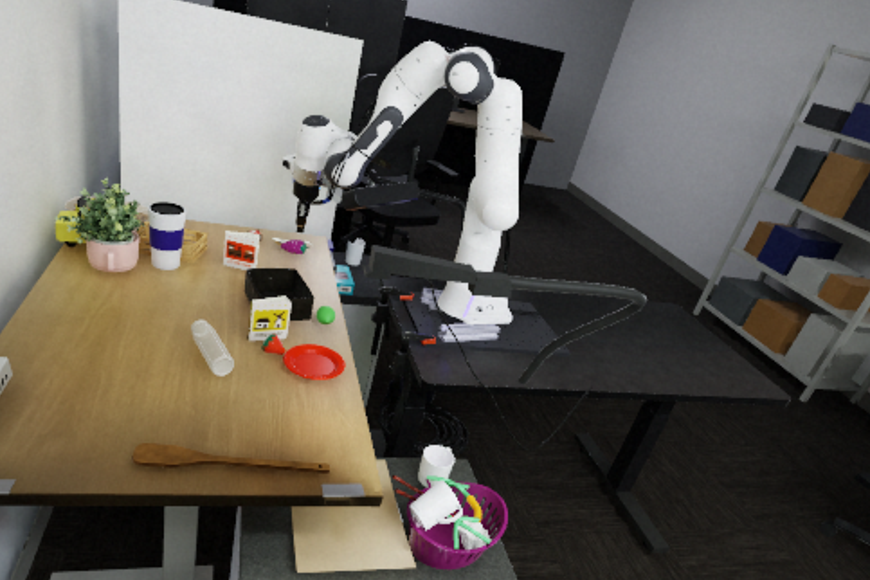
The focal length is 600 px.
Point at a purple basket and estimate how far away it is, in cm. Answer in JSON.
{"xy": [442, 539], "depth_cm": 126.3}
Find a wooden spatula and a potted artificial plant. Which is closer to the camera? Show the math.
Wooden spatula: at (145, 453), depth ≈ 100.9 cm
Potted artificial plant: at (105, 218), depth ≈ 143.2 cm
Comparison: 100.9 < 143.2
Answer: wooden spatula
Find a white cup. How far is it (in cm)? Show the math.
Location: (433, 510)
Opposite edges: (418, 522), (454, 495)
Size in pixels = √((454 − 418)² + (522 − 495)²) = 45 px
Real size ≈ 8.9 cm
Distance = focal length × real size ÷ size in pixels = 600 × 8.9 ÷ 45 = 118.7 cm
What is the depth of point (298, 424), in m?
1.170
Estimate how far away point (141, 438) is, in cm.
104.9
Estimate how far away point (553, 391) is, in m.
1.589
